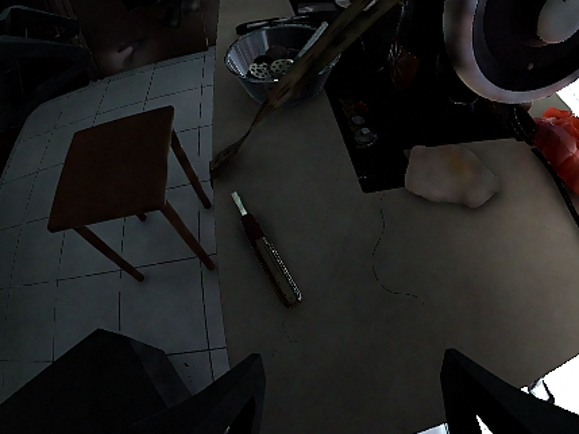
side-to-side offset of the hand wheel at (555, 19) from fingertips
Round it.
10 cm right

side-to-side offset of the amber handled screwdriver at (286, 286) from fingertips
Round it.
3 cm left

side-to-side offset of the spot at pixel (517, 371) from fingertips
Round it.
11 cm right

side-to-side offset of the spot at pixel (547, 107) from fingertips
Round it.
23 cm right

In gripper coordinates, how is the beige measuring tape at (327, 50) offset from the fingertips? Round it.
1 cm left, 12 cm up and 11 cm forward

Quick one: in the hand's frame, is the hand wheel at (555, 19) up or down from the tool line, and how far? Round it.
14 cm up

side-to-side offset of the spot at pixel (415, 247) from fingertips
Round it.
4 cm right

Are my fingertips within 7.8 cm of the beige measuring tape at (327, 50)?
no

